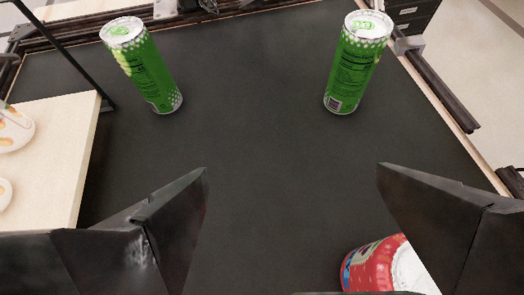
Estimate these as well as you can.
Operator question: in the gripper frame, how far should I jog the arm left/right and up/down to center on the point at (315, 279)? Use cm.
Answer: Right by 4 cm, then down by 18 cm
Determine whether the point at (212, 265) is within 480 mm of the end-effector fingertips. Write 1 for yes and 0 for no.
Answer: 1
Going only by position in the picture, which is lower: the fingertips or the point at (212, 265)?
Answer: The point at (212, 265)
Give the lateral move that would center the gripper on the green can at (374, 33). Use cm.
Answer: Right by 11 cm
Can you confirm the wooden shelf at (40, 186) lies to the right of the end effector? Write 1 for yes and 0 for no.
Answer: 0
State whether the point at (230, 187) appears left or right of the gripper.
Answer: Left
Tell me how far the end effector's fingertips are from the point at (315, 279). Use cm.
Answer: About 20 cm
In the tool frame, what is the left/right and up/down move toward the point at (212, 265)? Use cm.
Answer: Left by 7 cm, then down by 17 cm
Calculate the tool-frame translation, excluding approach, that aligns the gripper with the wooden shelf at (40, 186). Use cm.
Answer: Left by 28 cm, then down by 10 cm
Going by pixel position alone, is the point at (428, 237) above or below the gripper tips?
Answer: Below
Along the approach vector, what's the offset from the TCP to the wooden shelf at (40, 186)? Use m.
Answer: About 0.14 m
